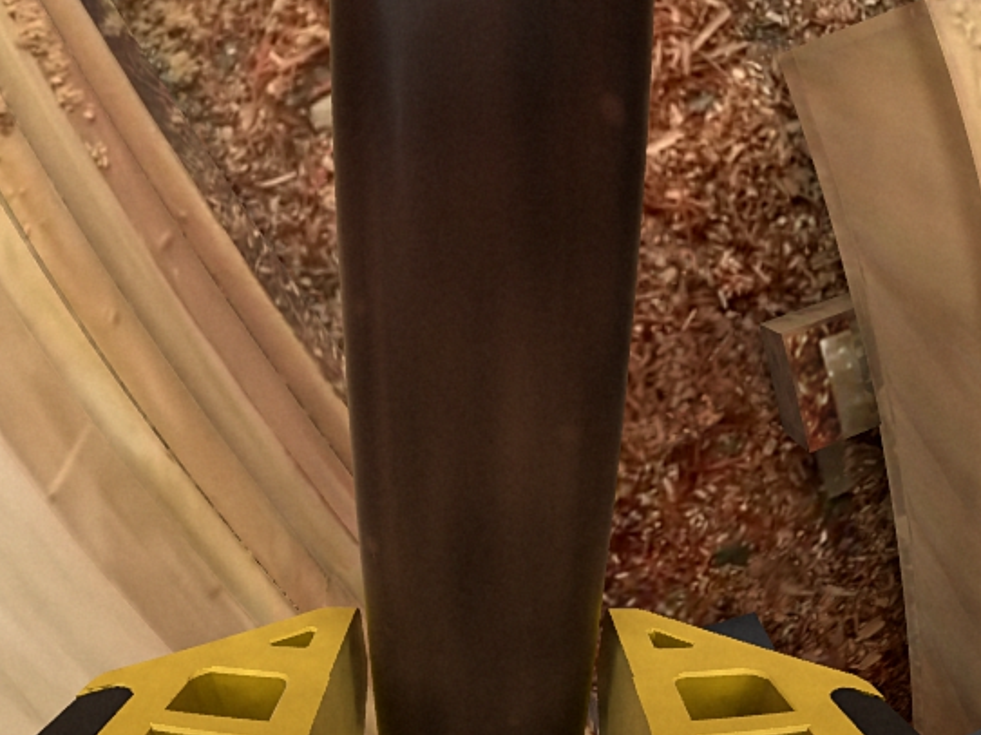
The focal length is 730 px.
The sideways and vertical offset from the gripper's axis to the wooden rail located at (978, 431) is 0.225 m right and 0.076 m down.
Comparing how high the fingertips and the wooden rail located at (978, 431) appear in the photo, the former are lower.
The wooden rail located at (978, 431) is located 0.294 m from the end effector's fingertips.
